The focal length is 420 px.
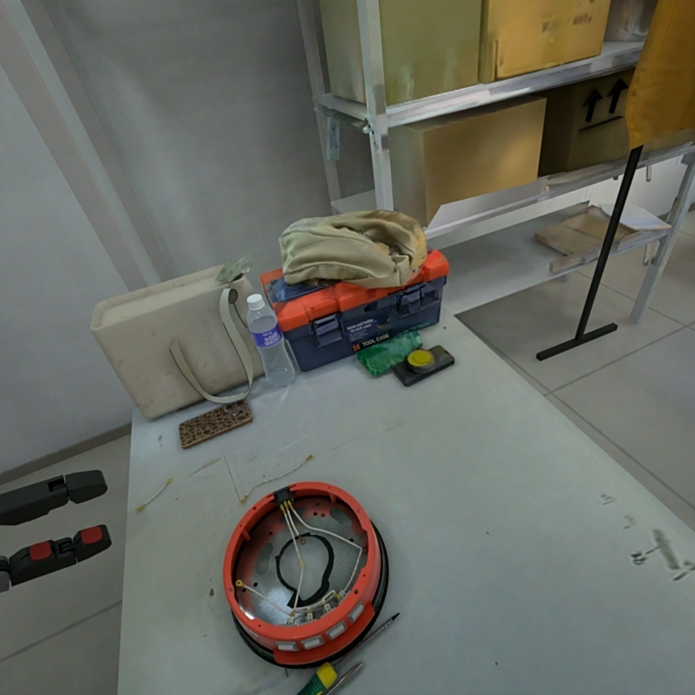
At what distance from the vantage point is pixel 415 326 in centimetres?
100.9

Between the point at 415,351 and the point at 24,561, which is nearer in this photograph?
the point at 24,561

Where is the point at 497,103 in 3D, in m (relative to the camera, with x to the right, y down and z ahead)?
(0.454, -0.739, 1.265)

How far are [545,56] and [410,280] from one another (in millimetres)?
837

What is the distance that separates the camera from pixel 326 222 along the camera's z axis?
2.835ft

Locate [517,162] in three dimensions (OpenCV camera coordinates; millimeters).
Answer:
(533, -583, 1314)

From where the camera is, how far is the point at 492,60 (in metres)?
1.113

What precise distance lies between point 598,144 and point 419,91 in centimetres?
71.8

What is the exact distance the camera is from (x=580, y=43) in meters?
1.171

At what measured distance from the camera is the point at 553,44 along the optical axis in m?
1.146

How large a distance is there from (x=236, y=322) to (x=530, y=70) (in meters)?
1.071

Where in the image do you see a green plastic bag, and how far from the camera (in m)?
[368,357], 0.945 m

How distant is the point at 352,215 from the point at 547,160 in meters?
1.000

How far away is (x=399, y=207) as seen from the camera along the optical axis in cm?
146.8

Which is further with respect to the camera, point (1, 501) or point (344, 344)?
point (344, 344)

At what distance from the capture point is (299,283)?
2.929ft

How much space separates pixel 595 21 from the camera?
1.152m

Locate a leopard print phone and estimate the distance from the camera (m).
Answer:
(242, 415), 0.882 m

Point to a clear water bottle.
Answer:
(277, 371)

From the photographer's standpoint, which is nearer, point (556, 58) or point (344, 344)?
point (344, 344)

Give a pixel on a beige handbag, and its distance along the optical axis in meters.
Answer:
(152, 328), 0.830 meters
